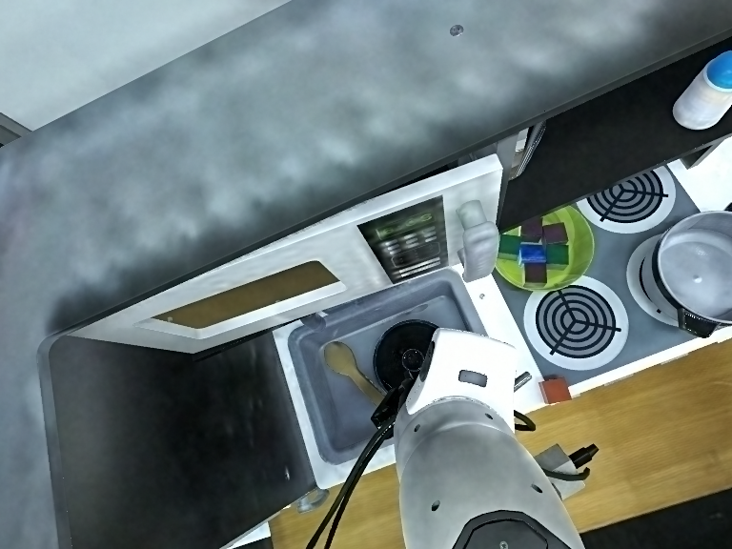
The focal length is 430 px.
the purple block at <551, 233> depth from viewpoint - 20.7 inches
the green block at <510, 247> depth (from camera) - 20.9 inches
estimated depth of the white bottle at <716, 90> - 12.0 inches
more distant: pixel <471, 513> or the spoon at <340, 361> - The spoon at <340, 361>
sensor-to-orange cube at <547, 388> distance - 19.1 inches
